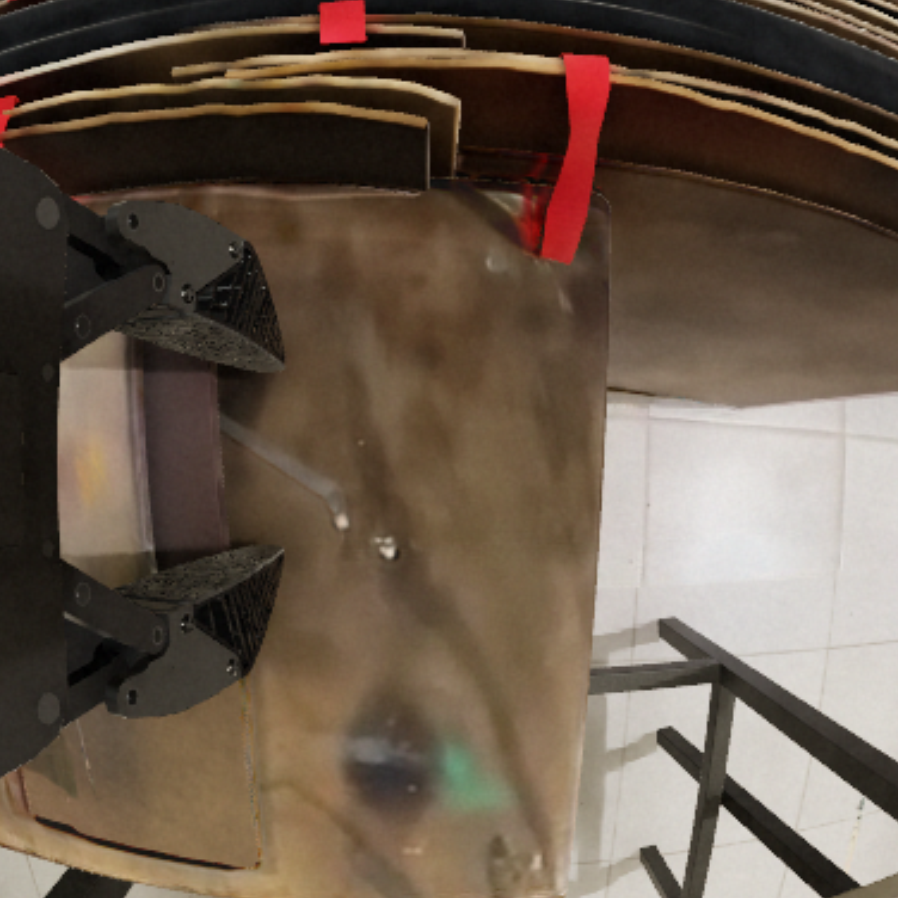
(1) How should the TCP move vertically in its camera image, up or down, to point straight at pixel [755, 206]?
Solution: up
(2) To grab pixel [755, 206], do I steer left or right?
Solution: right
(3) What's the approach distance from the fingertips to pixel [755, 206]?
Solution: 53 millimeters
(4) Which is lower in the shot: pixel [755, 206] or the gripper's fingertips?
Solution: the gripper's fingertips
